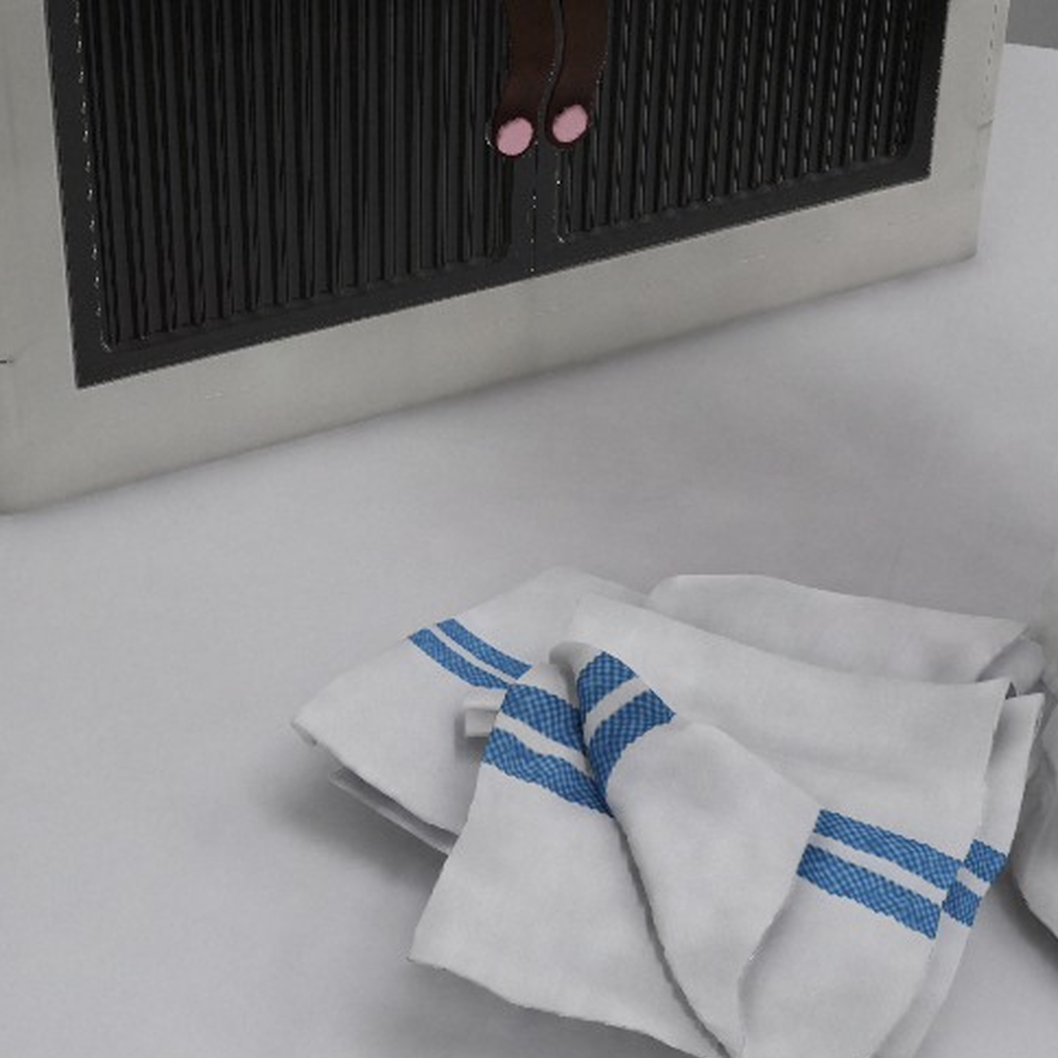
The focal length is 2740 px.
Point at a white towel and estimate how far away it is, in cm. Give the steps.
Pixel: (663, 785)
Edges: (476, 789), (981, 899)
Size in the image = sqrt((981 - 476)^2 + (899 - 789)^2) = 517 px
Physical size ≈ 15.1 cm
Distance from the camera = focal length * physical size / size in the image = 2740 * 15.1 / 517 = 80.0 cm
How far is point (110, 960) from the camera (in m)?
0.836
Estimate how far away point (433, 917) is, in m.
0.764
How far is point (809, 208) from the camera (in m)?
1.154
